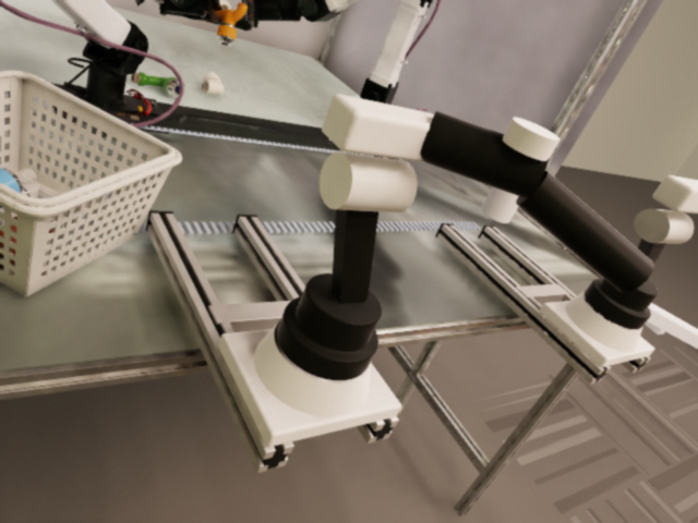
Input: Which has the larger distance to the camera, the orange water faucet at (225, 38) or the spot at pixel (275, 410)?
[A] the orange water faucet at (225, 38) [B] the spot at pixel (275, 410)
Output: A
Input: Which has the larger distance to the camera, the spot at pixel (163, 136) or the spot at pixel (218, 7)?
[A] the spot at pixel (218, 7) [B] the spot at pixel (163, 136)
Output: A
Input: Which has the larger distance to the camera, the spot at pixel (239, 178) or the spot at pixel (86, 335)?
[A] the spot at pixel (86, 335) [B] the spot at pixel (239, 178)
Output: B
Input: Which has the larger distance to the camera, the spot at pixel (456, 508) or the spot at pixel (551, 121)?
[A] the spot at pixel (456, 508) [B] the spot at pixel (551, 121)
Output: A
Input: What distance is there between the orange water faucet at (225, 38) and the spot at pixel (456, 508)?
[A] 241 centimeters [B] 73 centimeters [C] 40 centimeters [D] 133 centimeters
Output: D
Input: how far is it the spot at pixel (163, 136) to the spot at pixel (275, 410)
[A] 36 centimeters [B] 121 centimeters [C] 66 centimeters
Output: C
